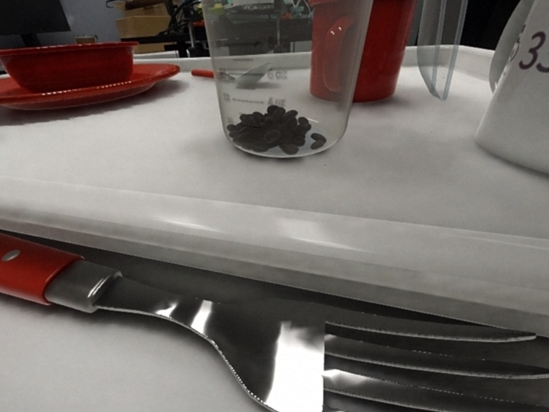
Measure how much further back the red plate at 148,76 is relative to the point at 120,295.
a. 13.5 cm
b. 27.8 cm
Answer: b
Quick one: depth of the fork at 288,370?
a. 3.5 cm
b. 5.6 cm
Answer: b
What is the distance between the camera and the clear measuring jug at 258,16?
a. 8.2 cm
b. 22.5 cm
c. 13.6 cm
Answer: a
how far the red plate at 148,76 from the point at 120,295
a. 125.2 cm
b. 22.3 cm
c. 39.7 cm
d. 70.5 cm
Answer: c
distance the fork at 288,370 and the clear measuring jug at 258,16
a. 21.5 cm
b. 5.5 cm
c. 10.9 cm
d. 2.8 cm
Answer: c
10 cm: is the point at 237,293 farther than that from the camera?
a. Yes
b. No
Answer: b
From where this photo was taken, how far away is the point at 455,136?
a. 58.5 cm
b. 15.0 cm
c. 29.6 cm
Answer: b
